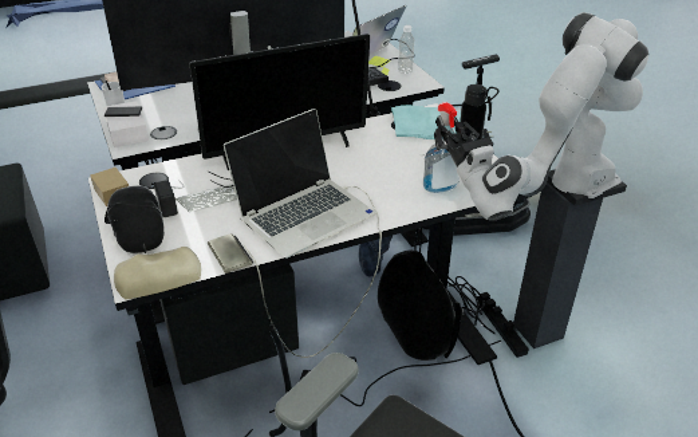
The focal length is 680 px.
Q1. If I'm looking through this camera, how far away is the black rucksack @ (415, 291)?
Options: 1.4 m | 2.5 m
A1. 2.5 m

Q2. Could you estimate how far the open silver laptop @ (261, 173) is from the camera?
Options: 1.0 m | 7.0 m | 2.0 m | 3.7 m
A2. 2.0 m

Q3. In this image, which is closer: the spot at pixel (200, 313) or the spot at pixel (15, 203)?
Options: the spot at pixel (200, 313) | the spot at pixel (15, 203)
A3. the spot at pixel (200, 313)

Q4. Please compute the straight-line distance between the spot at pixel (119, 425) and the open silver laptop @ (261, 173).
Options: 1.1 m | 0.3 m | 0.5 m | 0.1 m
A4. 1.1 m

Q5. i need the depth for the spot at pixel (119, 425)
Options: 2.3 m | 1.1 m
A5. 2.3 m

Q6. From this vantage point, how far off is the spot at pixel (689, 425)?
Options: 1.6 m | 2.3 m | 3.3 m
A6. 2.3 m

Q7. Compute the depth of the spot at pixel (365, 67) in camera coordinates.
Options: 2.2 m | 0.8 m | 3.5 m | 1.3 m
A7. 2.2 m

